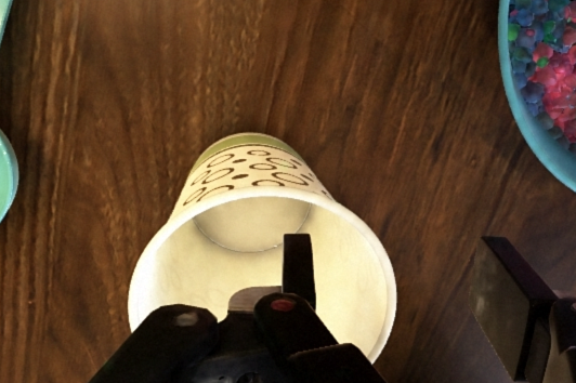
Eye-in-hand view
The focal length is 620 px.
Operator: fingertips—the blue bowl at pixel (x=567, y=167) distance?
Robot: ~125 millimetres.
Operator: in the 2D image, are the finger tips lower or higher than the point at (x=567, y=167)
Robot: Lower.
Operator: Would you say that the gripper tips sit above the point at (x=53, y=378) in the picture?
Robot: Yes.
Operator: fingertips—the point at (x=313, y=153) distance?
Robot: ~138 millimetres.
